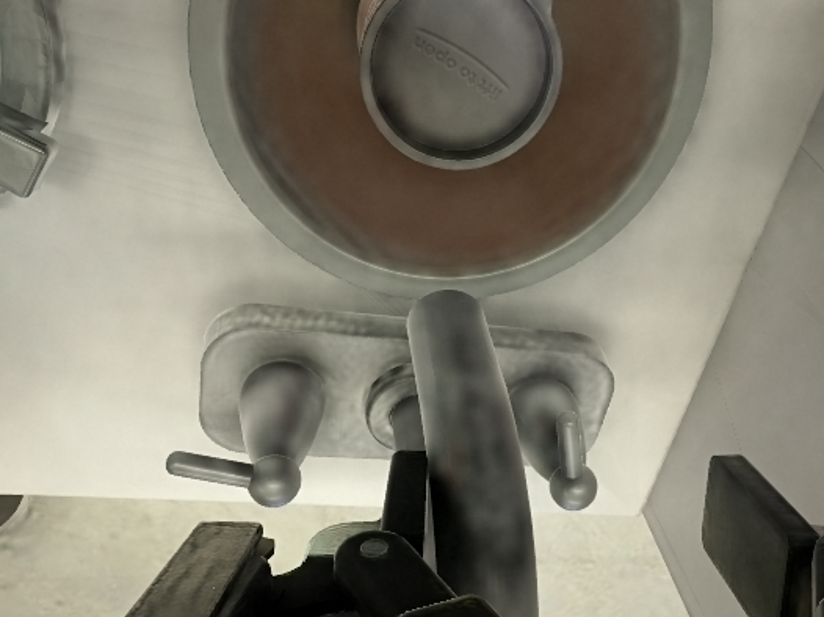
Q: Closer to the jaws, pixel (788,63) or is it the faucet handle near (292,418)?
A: The faucet handle near (292,418)
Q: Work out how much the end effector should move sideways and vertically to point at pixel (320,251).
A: 68 millimeters left, 34 millimeters up
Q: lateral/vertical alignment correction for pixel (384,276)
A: 46 millimeters left, 24 millimeters up
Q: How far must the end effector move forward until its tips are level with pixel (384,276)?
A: 120 millimeters
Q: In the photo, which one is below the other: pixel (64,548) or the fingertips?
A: Pixel (64,548)
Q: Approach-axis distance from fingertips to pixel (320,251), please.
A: 113 millimeters
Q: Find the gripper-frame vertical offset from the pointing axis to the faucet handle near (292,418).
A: 18 millimeters down
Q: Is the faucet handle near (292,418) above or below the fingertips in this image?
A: Above
